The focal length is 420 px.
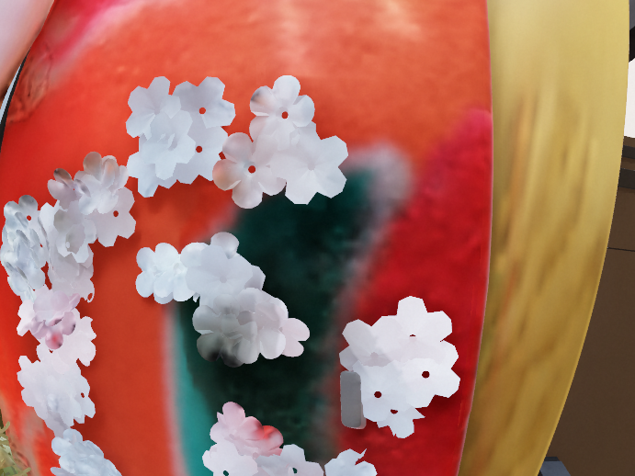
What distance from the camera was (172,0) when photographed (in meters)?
0.13

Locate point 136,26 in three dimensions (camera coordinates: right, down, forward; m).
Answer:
(-0.069, -0.079, 0.133)

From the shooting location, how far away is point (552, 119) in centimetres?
12.1

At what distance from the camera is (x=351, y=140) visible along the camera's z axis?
120mm

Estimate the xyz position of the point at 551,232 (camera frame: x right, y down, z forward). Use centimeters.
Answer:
(7.7, -0.3, 12.3)

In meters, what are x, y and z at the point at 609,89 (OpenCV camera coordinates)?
(0.101, -0.056, 0.116)

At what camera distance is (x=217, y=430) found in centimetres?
13.1

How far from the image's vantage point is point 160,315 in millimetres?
134

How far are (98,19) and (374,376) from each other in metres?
0.17

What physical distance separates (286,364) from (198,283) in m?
0.04

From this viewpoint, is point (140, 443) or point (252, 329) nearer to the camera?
point (252, 329)

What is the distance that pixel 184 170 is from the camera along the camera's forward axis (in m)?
0.13

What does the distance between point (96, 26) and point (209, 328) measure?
4.92 inches

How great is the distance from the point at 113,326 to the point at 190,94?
8.5 cm

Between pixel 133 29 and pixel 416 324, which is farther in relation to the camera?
pixel 133 29

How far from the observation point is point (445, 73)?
0.11 meters

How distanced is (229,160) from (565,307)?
11.9 centimetres

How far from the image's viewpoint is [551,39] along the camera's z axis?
0.393 feet

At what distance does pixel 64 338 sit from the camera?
137 millimetres

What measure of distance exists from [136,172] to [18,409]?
0.442 ft

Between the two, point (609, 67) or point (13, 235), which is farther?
point (13, 235)
